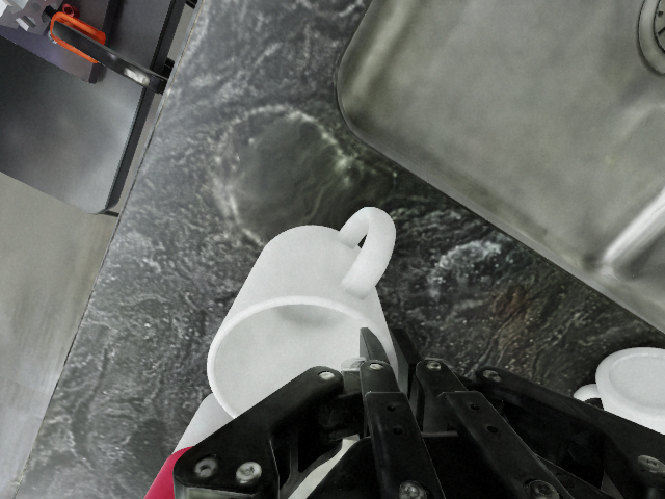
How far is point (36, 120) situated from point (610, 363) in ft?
1.89

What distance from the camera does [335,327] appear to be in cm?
22.3

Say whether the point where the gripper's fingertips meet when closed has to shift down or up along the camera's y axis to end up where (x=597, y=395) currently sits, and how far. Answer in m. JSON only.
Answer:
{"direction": "down", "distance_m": 0.073}

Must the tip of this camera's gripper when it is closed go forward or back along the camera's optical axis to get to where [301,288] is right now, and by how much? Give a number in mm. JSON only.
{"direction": "back", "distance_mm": 35}

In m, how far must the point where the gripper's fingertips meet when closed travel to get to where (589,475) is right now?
0.09

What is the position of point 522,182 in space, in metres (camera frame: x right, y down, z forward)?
(0.212, -0.075, 0.383)

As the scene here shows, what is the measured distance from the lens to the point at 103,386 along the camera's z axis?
1.042ft

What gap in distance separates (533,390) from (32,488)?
20.47 inches

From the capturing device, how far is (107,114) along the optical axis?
1.121ft

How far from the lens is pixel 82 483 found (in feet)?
1.22

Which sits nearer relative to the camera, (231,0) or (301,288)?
(301,288)

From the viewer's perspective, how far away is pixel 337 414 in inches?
4.54

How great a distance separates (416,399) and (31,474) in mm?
466

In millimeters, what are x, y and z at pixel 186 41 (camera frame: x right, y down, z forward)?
(-90, -128, 211)

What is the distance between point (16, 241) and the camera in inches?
47.26

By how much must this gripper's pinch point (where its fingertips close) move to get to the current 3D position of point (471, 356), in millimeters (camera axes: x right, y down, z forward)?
(97, 44, 130)

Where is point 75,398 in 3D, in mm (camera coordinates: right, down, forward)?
(-243, 141, 324)

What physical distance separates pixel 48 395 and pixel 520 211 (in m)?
1.91

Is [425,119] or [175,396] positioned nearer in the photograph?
[175,396]

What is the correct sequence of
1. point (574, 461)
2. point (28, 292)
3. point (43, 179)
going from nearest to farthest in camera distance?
1. point (574, 461)
2. point (43, 179)
3. point (28, 292)

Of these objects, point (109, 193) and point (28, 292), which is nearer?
point (109, 193)

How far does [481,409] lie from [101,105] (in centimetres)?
40.9

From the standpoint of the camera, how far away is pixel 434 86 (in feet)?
1.15

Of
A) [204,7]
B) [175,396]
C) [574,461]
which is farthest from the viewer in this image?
[175,396]

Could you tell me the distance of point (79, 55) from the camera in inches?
11.99

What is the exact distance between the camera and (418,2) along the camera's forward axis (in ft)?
1.05

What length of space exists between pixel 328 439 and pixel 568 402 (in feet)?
0.25
